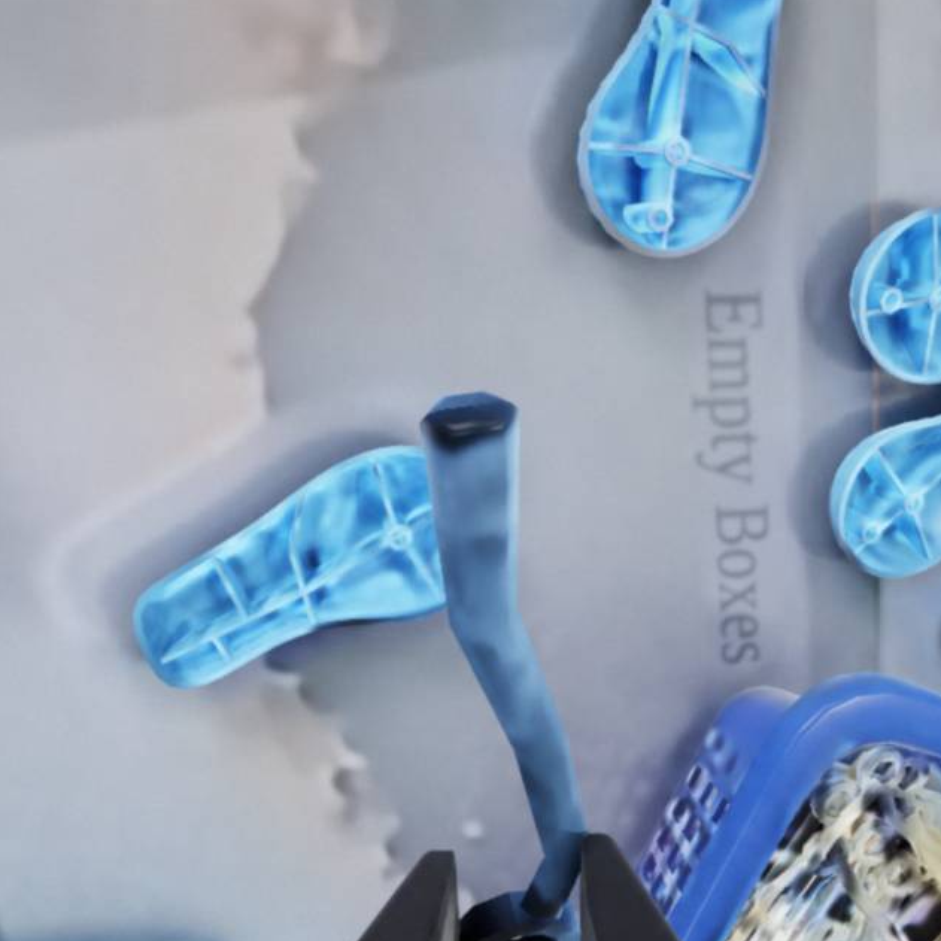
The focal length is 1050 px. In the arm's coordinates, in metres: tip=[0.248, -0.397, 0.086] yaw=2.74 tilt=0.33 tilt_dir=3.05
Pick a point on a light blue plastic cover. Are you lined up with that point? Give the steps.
Light blue plastic cover: pixel (925, 281)
Where the gripper would land: (360, 558)
Gap right in the image ~ 0.129 m
Gap up in the image ~ 0.047 m
Image right, in the arm's axes = (cos(yaw), sin(yaw)) = (cos(2.74), sin(2.74)) = (-0.920, 0.391)
Image up, in the arm's axes = (-sin(yaw), cos(yaw)) = (-0.391, -0.920)
Move = gap right * image right + gap up * image up = 0.129 * (-0.920, 0.391) + 0.047 * (-0.391, -0.920) = (-0.137, 0.007) m
Goal = tip + move = (0.248, -0.397) + (-0.137, 0.007) = (0.111, -0.390) m
Length of the move = sqrt((-0.137)**2 + 0.007**2) = 0.137 m
Lined up (within 0.02 m)? 0.137 >= 0.02, so no
